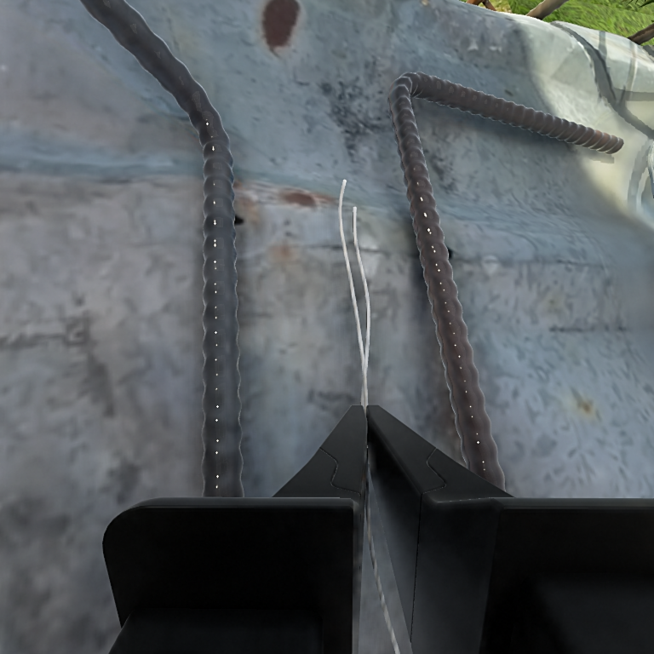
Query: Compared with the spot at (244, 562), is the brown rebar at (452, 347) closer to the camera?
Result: no
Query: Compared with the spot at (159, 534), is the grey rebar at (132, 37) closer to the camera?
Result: no
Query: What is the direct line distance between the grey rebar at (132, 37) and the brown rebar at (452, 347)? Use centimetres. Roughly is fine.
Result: ~15cm
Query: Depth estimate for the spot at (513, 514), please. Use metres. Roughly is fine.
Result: ~0.03m
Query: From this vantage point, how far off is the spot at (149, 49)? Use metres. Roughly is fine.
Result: ~0.11m
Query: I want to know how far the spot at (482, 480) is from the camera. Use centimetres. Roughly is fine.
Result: ~6cm
